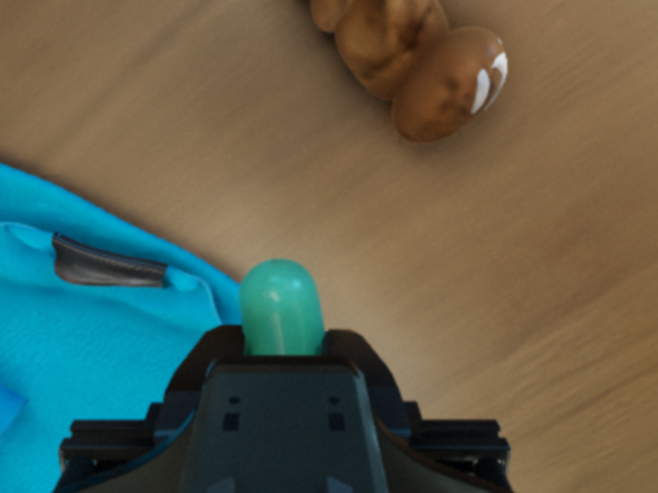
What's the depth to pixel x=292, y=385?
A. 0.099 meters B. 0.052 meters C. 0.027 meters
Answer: A
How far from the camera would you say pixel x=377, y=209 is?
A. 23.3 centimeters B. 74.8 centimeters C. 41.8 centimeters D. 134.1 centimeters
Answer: A
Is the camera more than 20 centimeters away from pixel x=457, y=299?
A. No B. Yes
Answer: B
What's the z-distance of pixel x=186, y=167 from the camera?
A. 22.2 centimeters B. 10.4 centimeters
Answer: A
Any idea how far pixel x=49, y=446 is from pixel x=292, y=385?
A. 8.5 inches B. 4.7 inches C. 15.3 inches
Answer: A
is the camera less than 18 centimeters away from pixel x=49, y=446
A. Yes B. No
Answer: B
